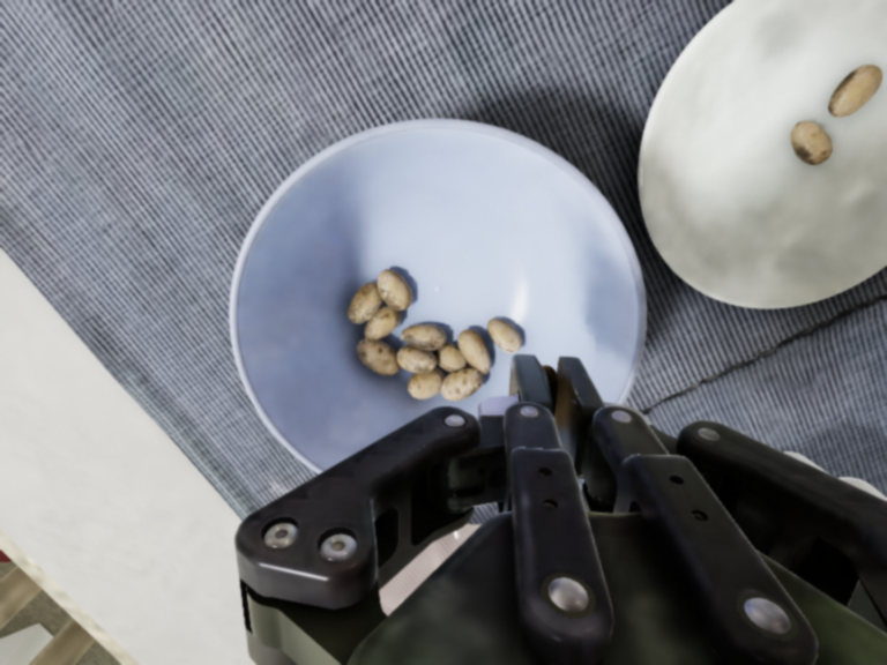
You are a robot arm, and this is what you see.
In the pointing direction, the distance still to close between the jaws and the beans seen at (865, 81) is 8.3 cm.
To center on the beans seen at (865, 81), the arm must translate right.
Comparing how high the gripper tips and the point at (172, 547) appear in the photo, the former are higher.
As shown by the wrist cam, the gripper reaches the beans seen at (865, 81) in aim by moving up.
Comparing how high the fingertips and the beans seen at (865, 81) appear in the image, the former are lower.
